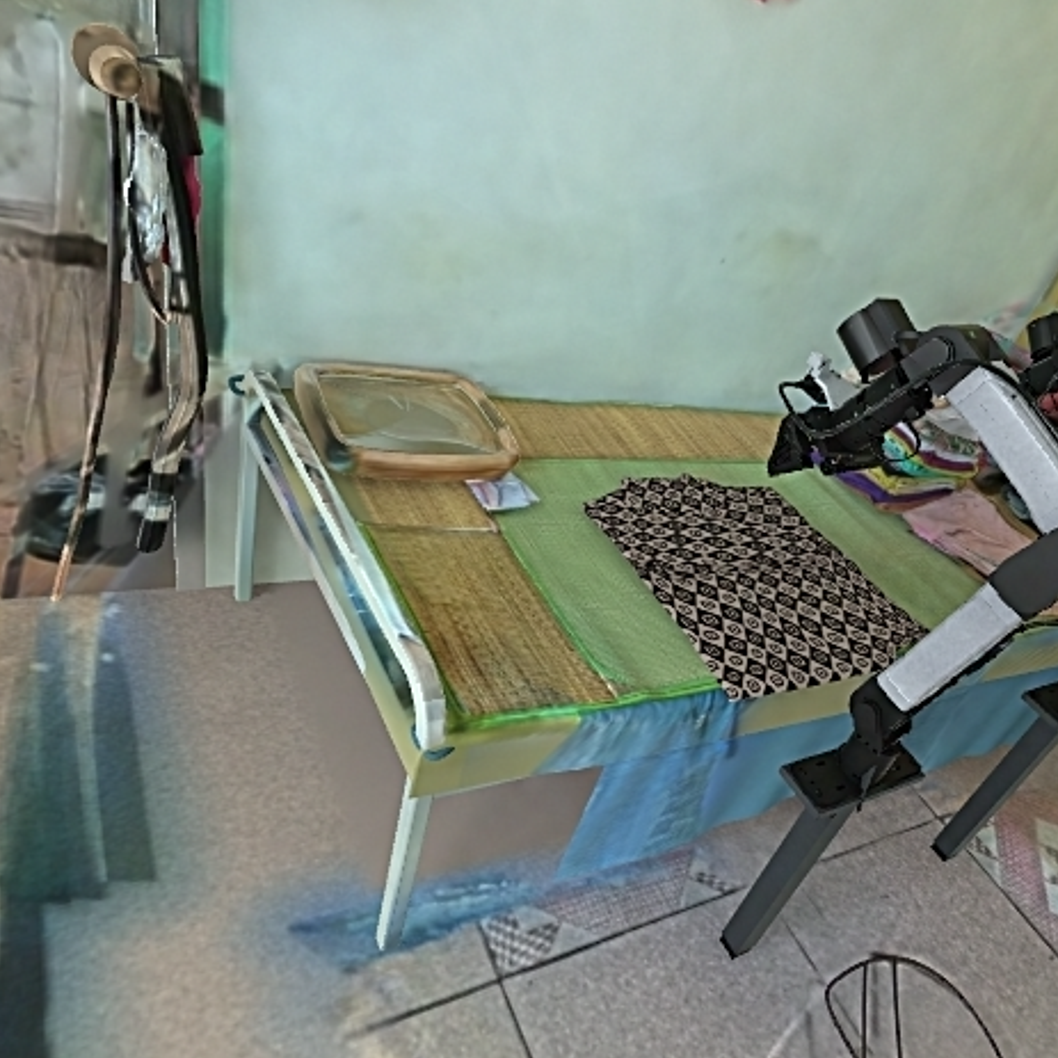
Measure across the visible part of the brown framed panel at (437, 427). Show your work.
Actual size: about 34.7 cm
Edges: (302, 415), (511, 434)
Size in the image = sqrt((511 - 302)^2 + (434 - 415)^2) = 210 px
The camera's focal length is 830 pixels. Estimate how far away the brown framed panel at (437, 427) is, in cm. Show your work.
Distance = focal length * actual size / size in the image = 830 * 34.7 / 210 = 137.1 cm
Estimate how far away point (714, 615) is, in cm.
130.5
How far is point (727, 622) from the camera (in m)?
1.300
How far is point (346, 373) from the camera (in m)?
1.463
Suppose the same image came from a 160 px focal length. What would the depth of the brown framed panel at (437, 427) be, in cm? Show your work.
Distance = focal length * actual size / size in the image = 160 * 34.7 / 210 = 26.4 cm
